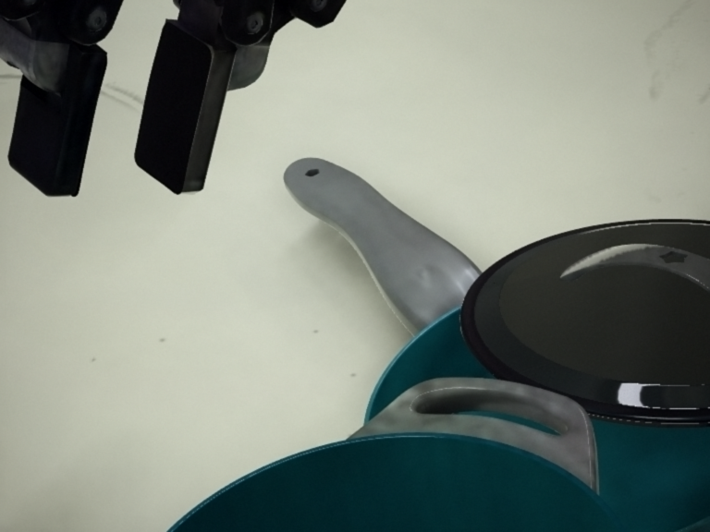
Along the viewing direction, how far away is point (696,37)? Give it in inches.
~31 inches

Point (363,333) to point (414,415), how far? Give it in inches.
~6 inches

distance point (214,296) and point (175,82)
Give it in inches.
~7 inches

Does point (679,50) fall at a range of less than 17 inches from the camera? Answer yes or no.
No

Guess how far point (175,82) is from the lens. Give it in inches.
~22 inches

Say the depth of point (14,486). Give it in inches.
~26 inches

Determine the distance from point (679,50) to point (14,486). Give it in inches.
~11 inches

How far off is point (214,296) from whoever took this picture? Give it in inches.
~28 inches

